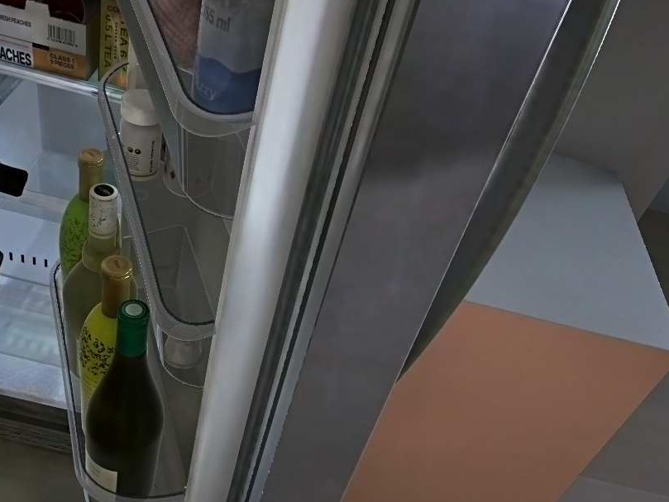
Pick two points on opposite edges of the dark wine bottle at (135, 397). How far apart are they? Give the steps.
True size ≈ 6.7 cm
Endpoints: (94, 390), (162, 402)
Size in pixels = √((162 - 94)² + (402 - 390)²) = 69 px
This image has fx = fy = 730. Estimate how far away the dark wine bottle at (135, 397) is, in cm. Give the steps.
Depth = focal length · true size / size in pixels = 730 · 6.7 / 69 = 70.9 cm
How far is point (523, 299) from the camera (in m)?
1.203
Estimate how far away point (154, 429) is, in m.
0.720
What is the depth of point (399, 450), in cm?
145.3
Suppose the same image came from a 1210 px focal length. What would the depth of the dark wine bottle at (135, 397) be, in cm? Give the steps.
Depth = focal length · true size / size in pixels = 1210 · 6.7 / 69 = 117.5 cm
